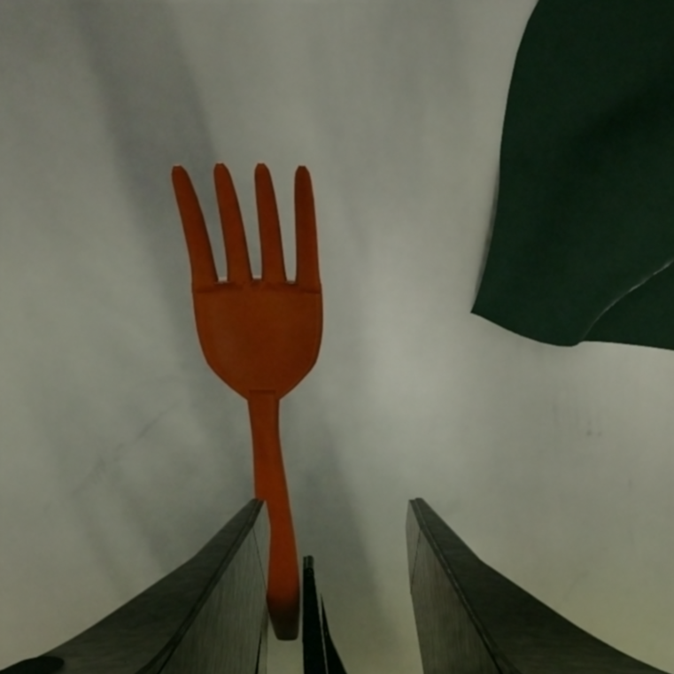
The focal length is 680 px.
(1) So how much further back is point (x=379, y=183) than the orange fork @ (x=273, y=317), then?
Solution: Along the depth axis, point (x=379, y=183) lies beyond the orange fork @ (x=273, y=317) by 5.5 centimetres.
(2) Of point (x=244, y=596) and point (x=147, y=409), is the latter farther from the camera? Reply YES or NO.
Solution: YES.
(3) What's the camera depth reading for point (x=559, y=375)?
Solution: The camera is separated from point (x=559, y=375) by 22.8 centimetres.
